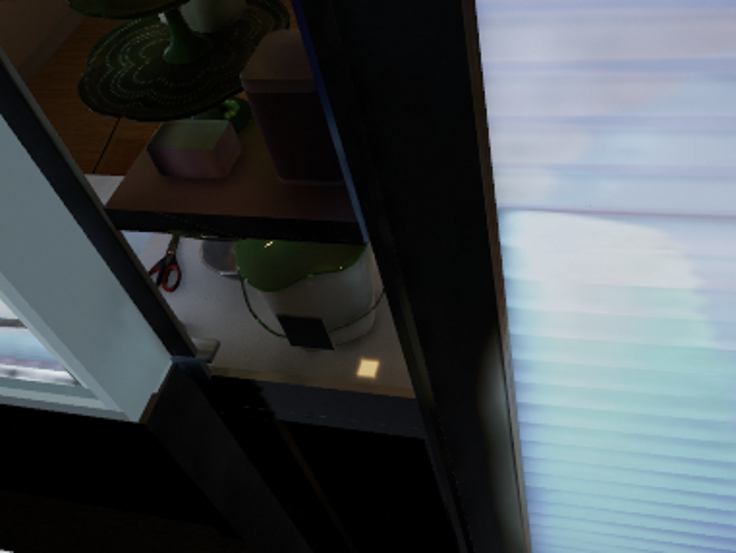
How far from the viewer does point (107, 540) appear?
237.9 cm

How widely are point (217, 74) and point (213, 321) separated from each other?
707 millimetres

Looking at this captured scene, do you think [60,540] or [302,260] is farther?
[60,540]

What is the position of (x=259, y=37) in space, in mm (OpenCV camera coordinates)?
(-153, -339, 1102)

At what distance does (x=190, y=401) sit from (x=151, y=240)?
56.9 cm

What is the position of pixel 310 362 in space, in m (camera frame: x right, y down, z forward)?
(-0.117, 0.174, 1.515)

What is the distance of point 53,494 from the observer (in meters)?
2.368

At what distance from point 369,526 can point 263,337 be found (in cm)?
63.9

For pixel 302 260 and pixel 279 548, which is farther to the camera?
pixel 279 548

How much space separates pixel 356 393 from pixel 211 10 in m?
0.654

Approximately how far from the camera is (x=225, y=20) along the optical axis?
112.2cm

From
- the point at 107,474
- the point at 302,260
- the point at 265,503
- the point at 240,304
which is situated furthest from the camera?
the point at 107,474

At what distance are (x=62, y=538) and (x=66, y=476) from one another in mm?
354

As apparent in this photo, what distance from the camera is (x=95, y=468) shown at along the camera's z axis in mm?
2081

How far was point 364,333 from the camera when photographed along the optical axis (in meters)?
1.526

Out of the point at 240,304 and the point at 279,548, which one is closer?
the point at 240,304

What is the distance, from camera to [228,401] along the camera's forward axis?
1.476m

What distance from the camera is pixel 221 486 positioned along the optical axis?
1567 millimetres

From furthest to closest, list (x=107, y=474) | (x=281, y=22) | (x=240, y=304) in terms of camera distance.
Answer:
(x=107, y=474)
(x=240, y=304)
(x=281, y=22)

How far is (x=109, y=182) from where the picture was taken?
206.3cm

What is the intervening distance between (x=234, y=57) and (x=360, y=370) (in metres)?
0.653

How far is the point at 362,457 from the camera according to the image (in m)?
1.585

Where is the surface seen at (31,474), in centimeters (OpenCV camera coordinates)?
(-99.8, 59.1, 226.8)
